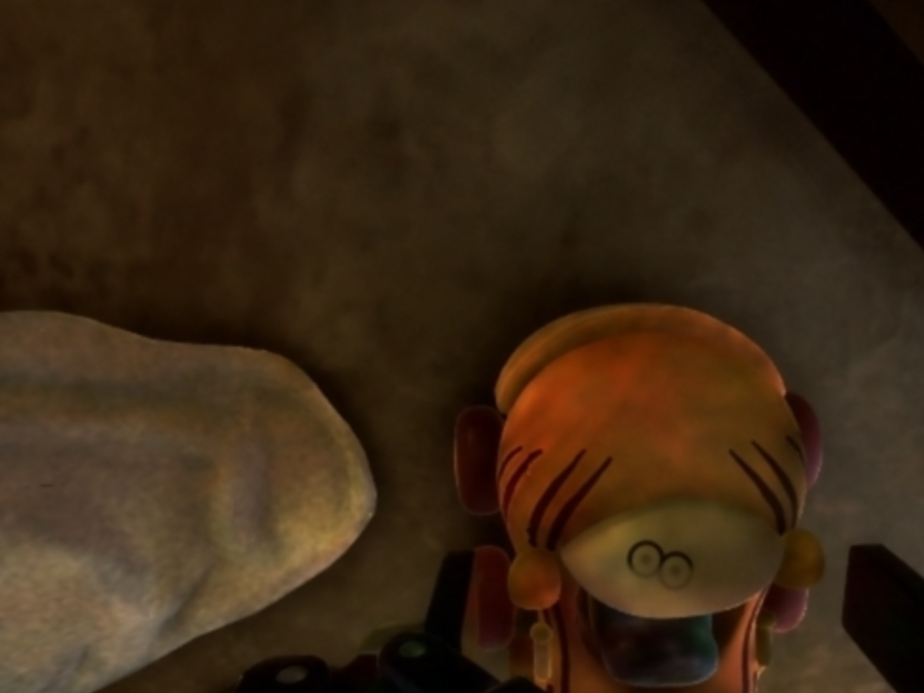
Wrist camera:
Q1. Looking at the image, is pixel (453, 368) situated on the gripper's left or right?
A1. I'd say left.

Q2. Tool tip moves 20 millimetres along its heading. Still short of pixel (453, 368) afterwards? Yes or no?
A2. Yes.

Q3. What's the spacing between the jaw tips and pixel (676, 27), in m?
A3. About 0.136 metres.

